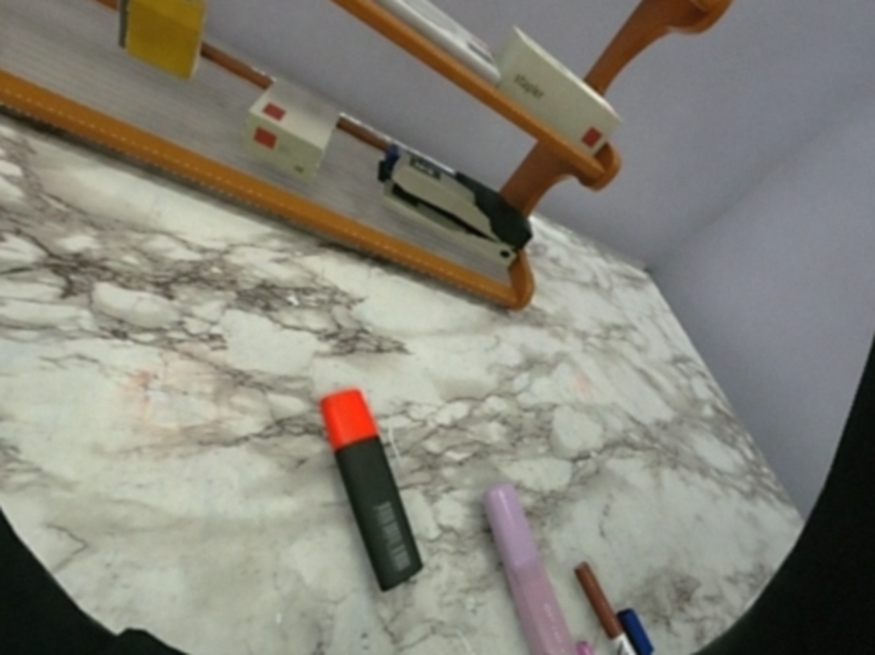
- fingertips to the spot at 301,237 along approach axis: 23.5 centimetres.
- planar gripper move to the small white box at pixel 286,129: Left 13.8 centimetres / up 20.6 centimetres.
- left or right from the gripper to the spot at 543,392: Right.
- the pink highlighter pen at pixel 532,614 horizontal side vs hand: Right.
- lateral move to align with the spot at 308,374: Left 9.9 centimetres.
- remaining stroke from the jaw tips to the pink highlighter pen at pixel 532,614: 12.7 centimetres.
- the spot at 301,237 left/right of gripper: Left.
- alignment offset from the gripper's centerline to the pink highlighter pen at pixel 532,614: Right 3.7 centimetres / down 9.6 centimetres.
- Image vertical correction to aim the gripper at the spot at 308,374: Up.
